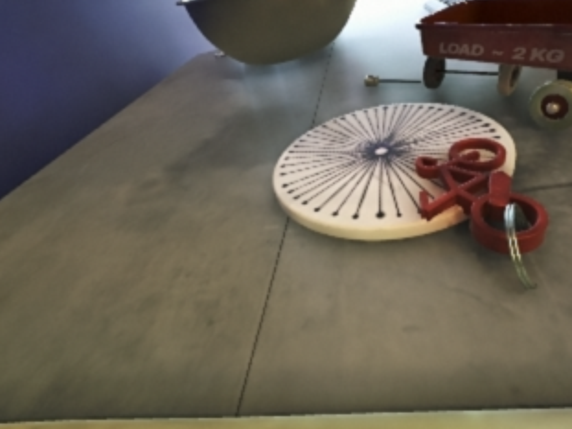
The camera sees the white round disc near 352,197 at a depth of 13.2 cm.
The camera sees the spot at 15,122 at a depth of 29.3 cm.
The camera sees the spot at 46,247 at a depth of 18.4 cm.
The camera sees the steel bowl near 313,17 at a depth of 29.7 cm.
